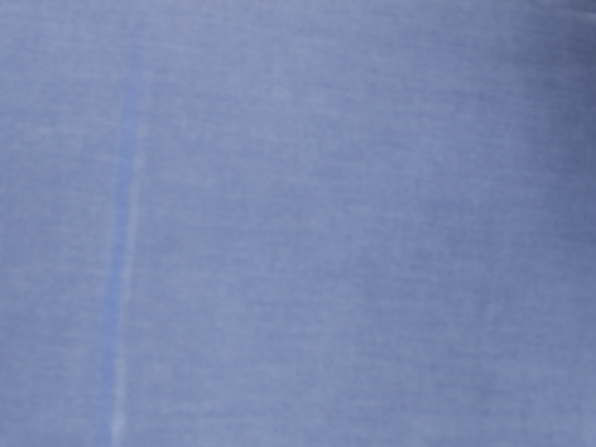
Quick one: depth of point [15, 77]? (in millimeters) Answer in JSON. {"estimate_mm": 218}
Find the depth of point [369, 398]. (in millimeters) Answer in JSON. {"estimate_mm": 224}
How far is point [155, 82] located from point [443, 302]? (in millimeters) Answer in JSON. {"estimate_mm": 106}
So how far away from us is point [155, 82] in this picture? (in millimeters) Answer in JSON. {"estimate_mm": 226}
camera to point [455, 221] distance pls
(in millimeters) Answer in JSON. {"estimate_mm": 240}
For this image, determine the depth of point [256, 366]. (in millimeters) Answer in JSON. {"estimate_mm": 218}
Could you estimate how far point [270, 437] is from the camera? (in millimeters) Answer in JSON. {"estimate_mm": 215}
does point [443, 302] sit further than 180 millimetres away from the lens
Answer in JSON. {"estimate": true}
